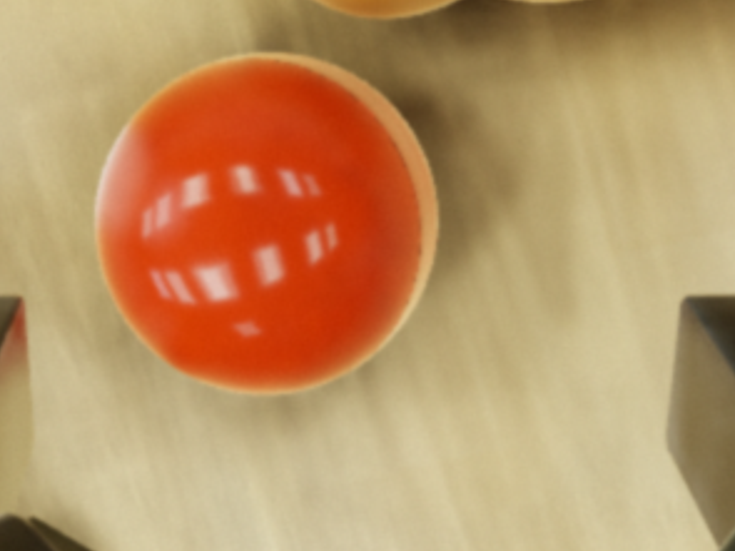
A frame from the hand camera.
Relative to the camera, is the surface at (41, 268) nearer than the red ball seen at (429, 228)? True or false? false
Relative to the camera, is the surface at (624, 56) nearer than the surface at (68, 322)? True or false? true
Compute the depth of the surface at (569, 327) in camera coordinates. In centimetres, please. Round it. 25 centimetres
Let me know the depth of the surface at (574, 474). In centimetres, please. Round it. 26 centimetres
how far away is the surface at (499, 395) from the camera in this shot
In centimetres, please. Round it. 26 centimetres
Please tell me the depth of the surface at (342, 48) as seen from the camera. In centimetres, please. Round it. 25 centimetres
